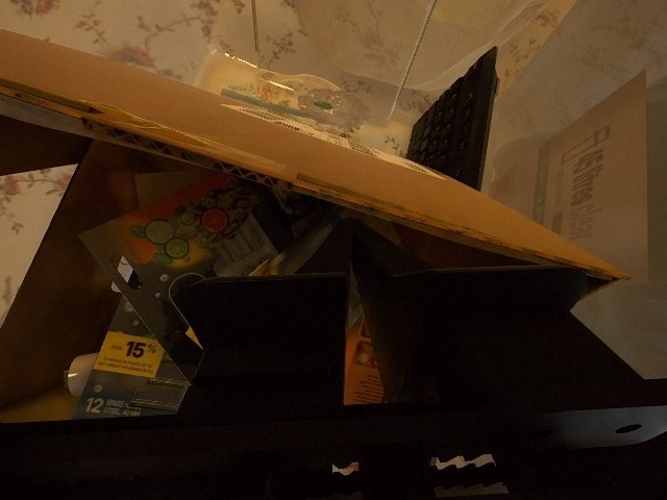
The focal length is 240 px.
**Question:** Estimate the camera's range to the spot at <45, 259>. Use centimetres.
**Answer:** 18cm

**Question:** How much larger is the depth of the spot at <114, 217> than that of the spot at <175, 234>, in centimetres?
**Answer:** 4cm

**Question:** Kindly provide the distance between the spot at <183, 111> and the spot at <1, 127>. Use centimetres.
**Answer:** 15cm

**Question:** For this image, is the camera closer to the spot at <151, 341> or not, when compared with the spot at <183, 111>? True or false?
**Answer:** false

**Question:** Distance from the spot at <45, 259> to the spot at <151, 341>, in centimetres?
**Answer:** 10cm

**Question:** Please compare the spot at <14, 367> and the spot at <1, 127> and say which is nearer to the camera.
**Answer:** the spot at <1, 127>

